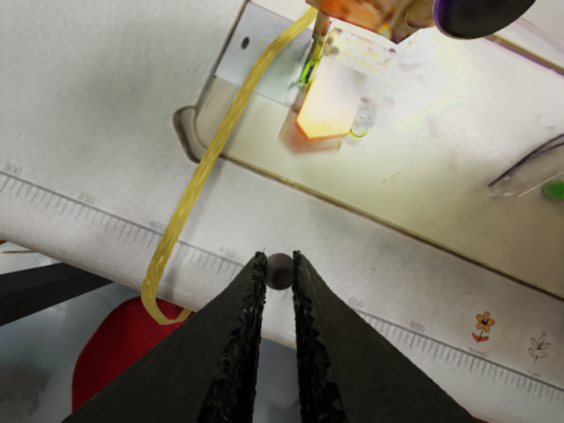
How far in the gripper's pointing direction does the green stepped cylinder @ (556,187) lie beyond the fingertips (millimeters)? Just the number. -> 76
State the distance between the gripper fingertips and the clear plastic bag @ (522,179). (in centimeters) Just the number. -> 20.9
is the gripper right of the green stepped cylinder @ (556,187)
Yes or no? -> No.
